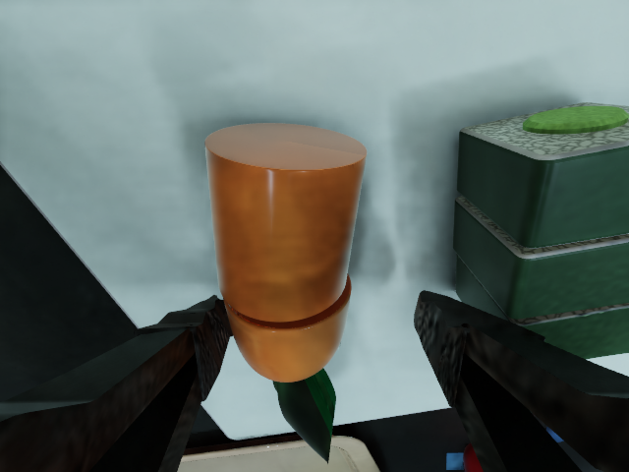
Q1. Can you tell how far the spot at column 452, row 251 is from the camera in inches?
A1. 4.3 inches.

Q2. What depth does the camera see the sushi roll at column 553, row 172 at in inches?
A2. 2.2 inches.

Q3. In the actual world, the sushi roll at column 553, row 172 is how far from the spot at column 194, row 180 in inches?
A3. 3.8 inches.

